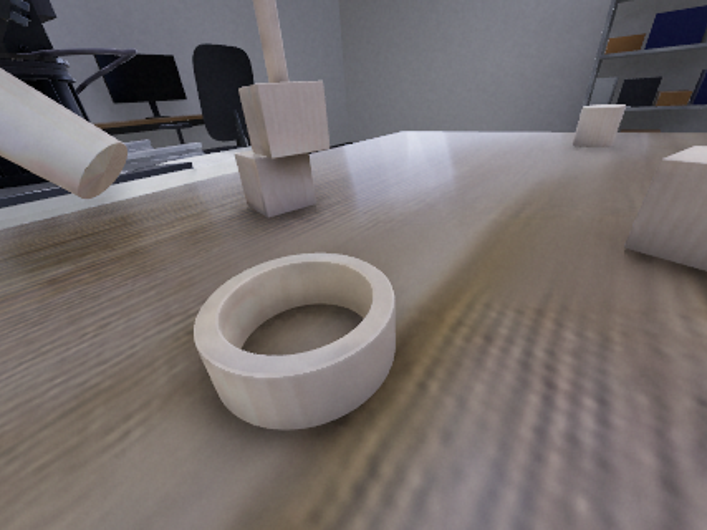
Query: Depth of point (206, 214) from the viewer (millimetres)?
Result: 167 millimetres
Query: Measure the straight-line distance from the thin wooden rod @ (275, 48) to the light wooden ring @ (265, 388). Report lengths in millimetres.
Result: 137 millimetres
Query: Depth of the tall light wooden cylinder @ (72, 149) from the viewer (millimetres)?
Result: 115 millimetres
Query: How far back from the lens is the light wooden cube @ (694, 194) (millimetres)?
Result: 82 millimetres
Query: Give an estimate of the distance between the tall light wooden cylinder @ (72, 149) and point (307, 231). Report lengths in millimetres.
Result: 94 millimetres
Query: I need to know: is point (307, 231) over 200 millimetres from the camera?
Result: no
